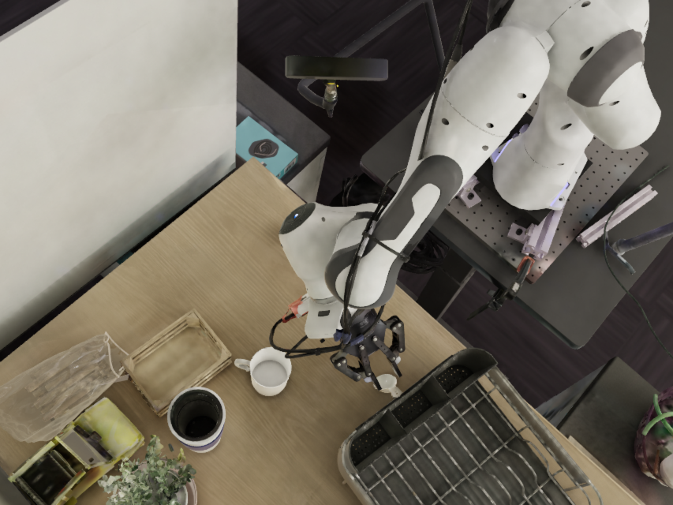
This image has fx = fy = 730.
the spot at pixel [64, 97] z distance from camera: 3.4 feet
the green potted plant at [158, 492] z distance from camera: 3.6 feet
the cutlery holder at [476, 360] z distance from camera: 4.2 feet
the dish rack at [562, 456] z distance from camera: 4.1 feet
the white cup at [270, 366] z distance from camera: 4.4 feet
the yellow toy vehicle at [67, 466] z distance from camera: 3.8 feet
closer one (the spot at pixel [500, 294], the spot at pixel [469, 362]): the spot at pixel [469, 362]
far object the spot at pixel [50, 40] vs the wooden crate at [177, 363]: the wooden crate at [177, 363]
